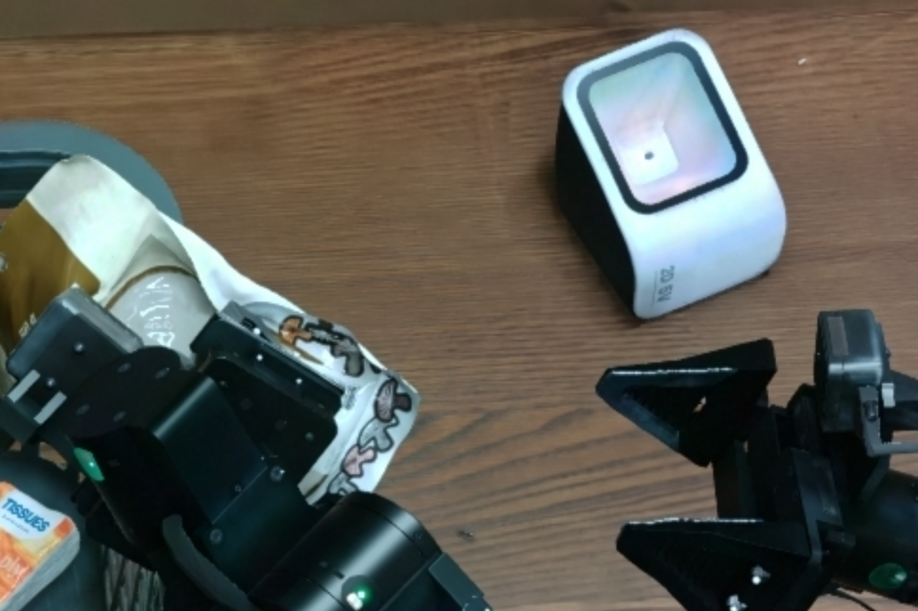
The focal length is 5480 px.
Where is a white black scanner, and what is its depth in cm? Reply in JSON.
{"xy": [666, 99], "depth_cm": 290.4}
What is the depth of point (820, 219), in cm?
293.9
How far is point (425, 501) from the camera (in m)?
2.854
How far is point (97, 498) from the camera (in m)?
2.348
